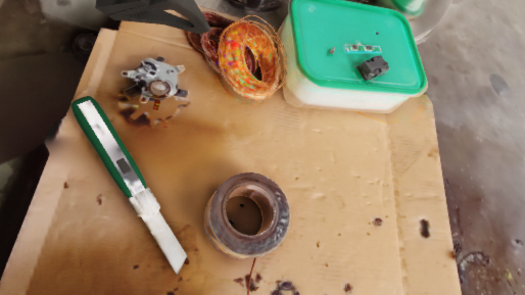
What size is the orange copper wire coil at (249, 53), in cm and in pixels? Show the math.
Physical size ≈ 10.2 cm
Edge pixels: (244, 20), (256, 100)
Size in pixels = sqrt((256 - 244)^2 + (100 - 20)^2) = 81 px
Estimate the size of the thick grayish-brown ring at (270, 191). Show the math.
Physical size ≈ 9.1 cm
Edge pixels: (215, 250), (278, 186)
Size in pixels = sqrt((278 - 215)^2 + (250 - 186)^2) = 90 px
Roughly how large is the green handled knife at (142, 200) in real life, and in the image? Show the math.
Physical size ≈ 20.3 cm
Edge pixels: (79, 99), (182, 264)
Size in pixels = sqrt((182 - 79)^2 + (264 - 99)^2) = 195 px
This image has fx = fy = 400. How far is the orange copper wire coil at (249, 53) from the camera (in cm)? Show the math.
Distance = focal length * physical size / size in pixels = 400 * 10.2 / 81 = 50.4 cm
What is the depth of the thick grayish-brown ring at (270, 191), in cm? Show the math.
Distance = focal length * physical size / size in pixels = 400 * 9.1 / 90 = 40.4 cm
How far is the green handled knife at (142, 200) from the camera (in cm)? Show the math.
Distance = focal length * physical size / size in pixels = 400 * 20.3 / 195 = 41.6 cm
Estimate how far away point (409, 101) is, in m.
0.618
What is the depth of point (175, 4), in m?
0.288
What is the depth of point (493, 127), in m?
0.681
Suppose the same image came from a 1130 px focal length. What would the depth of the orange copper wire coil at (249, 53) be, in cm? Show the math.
Distance = focal length * physical size / size in pixels = 1130 * 10.2 / 81 = 142.3 cm
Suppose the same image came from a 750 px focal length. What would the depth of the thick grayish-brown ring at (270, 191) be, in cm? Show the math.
Distance = focal length * physical size / size in pixels = 750 * 9.1 / 90 = 75.8 cm
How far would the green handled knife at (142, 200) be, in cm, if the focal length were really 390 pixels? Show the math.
Distance = focal length * physical size / size in pixels = 390 * 20.3 / 195 = 40.6 cm
